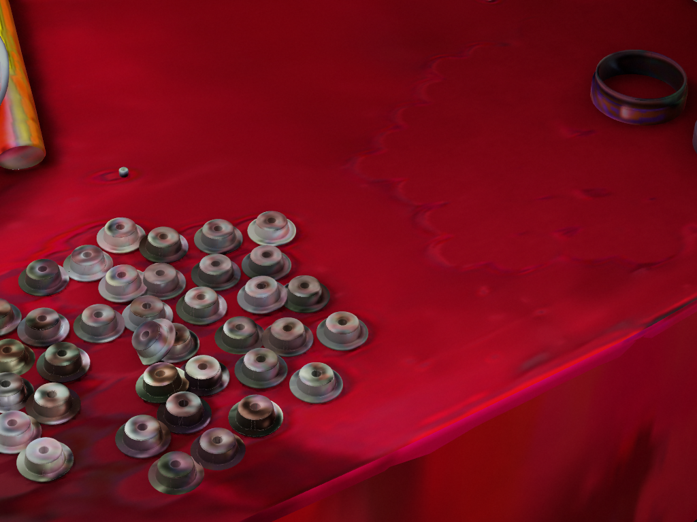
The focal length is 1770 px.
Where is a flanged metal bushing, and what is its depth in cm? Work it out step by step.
Position in the image: (50, 279)
Edge pixels: (18, 277), (69, 277)
Apparent span = 69 - 18 = 51 px
True span ≈ 3.4 cm
Distance from the camera = focal length × true span / apparent span = 1770 × 3.4 / 51 = 118.0 cm
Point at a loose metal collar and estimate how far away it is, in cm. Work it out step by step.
Position in the image: (631, 108)
Edge pixels: (592, 80), (687, 94)
Apparent span = √((687 - 592)² + (94 - 80)²) = 96 px
True span ≈ 7.3 cm
Distance from the camera = focal length × true span / apparent span = 1770 × 7.3 / 96 = 134.6 cm
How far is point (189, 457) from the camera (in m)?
1.05
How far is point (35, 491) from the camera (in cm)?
104.1
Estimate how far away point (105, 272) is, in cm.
119.2
